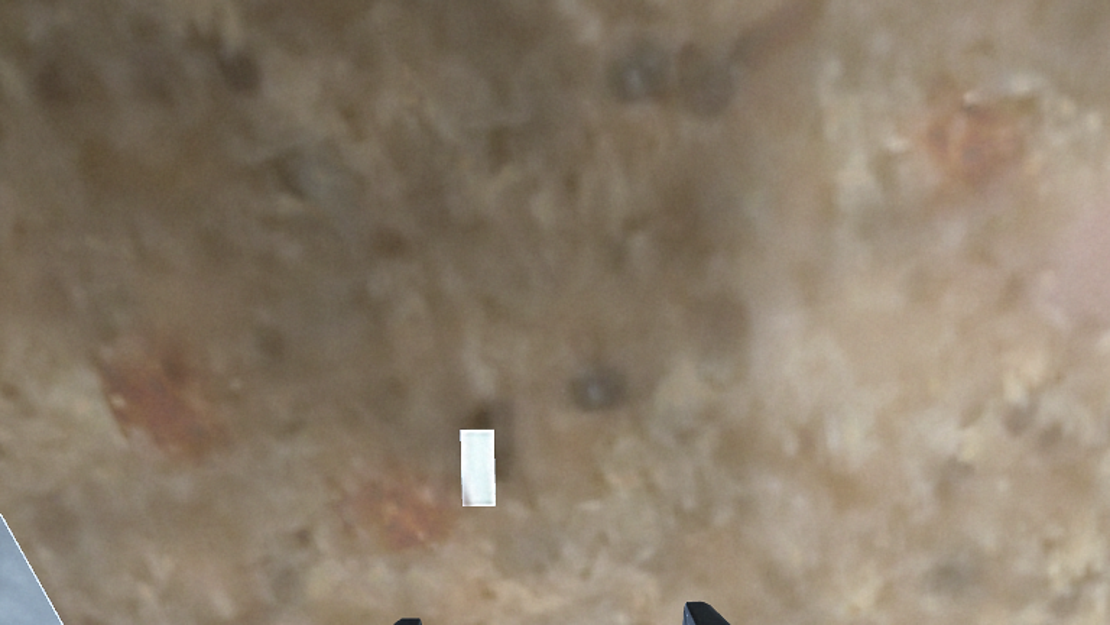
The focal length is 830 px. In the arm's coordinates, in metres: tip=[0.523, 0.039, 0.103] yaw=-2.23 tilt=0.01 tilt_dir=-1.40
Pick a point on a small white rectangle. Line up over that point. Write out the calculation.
Small white rectangle: at (473, 485)
Where the gripper would land: (549, 484)
Offset right in the image ~ -0.014 m
Offset up in the image ~ 0.002 m
Image right, in the arm's axes = (cos(yaw), sin(yaw)) = (cos(-2.23), sin(-2.23)) = (-0.612, -0.790)
Image up, in the arm's axes = (-sin(yaw), cos(yaw)) = (0.790, -0.612)
Move = offset right * image right + offset up * image up = -0.014 * (-0.612, -0.790) + 0.002 * (0.790, -0.612) = (0.010, 0.010) m
Goal = tip + move = (0.523, 0.039) + (0.010, 0.010) = (0.533, 0.049) m
Distance to move = sqrt(0.010**2 + 0.010**2) = 0.014 m
Lined up already (within 0.02 m)? 0.014 < 0.02, so yes
